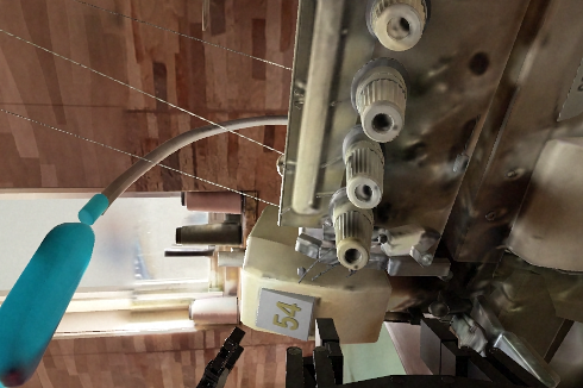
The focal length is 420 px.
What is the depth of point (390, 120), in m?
0.159
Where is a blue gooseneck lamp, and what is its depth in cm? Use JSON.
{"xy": [36, 286], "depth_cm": 17.8}
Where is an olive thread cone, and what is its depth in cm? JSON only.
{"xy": [198, 233], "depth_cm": 78.0}
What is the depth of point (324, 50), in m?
0.190
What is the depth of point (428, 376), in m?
0.132
